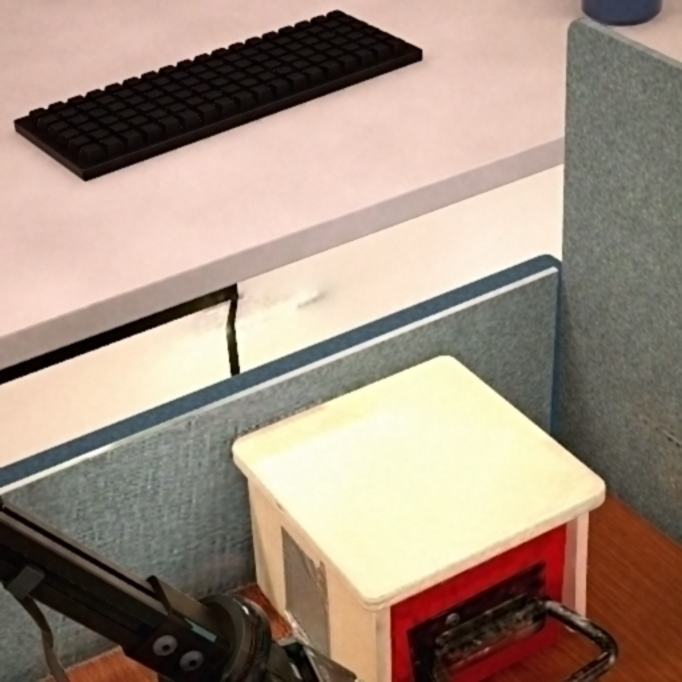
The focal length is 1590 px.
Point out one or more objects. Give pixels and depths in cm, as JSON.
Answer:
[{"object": "black keyboard", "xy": [192, 97], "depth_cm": 139.9}, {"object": "white drawer box", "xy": [406, 489], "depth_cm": 85.3}]

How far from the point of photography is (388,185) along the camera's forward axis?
4.211ft

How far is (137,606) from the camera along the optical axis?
55.1 centimetres

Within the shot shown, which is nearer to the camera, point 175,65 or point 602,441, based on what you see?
point 602,441

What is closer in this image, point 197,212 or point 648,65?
point 648,65

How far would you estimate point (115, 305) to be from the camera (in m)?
1.17

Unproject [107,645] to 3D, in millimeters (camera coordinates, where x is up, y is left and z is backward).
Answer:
(-179, 138, -936)

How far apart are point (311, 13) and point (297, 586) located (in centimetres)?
85.3

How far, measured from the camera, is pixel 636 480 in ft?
3.29

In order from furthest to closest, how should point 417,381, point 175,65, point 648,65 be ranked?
point 175,65 > point 417,381 > point 648,65

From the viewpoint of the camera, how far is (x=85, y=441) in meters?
1.11

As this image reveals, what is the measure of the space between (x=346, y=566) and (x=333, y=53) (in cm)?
75.9

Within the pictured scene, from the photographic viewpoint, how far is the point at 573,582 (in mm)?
881

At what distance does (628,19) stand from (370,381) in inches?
27.81

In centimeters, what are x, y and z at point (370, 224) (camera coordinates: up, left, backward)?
(9.3, -2.4, -126.9)

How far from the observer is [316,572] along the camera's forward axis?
2.790 feet

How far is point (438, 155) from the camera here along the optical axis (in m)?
1.32

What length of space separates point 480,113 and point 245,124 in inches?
8.08
